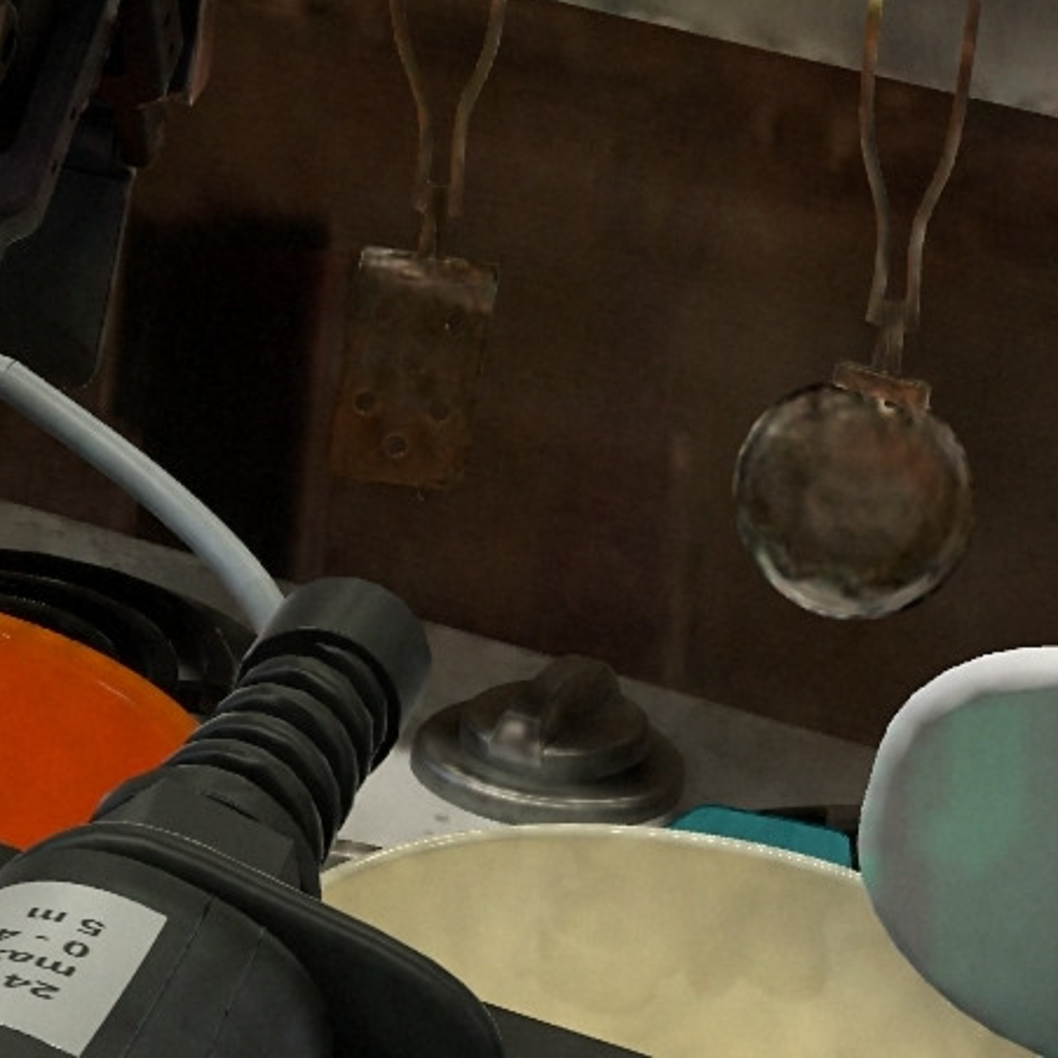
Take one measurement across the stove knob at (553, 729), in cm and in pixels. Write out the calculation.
True size ~ 2.2 cm
Endpoints: (531, 678), (576, 780)
Size in the image = sqrt((576 - 531)**2 + (780 - 678)**2) = 111 px
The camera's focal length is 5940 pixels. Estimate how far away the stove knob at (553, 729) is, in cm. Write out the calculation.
Distance from the camera = focal length * true size / size in the image = 5940 * 2.2 / 111 = 117.7 cm
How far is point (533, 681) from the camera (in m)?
1.151
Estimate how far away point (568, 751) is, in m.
1.144
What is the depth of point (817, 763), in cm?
117.7
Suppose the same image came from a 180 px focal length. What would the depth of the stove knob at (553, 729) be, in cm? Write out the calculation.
Distance from the camera = focal length * true size / size in the image = 180 * 2.2 / 111 = 3.6 cm
